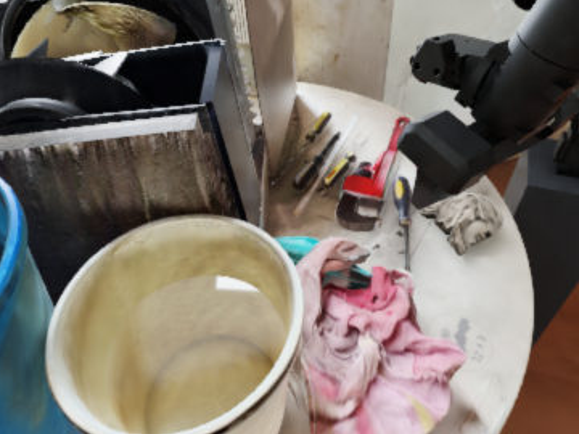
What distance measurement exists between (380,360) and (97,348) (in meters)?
0.263

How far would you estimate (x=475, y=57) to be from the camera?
0.345 meters

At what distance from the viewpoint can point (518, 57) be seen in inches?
12.42

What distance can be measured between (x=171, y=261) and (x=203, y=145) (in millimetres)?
133

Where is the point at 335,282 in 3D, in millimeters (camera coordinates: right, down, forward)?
(53, 78, 528)

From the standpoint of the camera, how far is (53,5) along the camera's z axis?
526 mm

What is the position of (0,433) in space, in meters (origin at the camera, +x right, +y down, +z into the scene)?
(-0.191, 0.143, 0.283)

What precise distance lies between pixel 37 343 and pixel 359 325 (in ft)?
0.951

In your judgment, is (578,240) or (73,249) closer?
(73,249)

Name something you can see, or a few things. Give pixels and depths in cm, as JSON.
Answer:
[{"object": "beige rag", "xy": [467, 211], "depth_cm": 60.7}, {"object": "red pipe wrench", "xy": [367, 179], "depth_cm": 68.9}]

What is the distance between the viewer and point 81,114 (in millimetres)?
395

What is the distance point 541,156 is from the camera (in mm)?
754

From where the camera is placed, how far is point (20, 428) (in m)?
0.301

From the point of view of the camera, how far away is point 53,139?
1.210 ft

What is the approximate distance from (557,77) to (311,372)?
1.061 ft

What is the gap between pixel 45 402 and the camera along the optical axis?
329 mm

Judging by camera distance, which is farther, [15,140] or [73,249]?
[73,249]

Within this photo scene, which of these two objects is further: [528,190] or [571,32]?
[528,190]
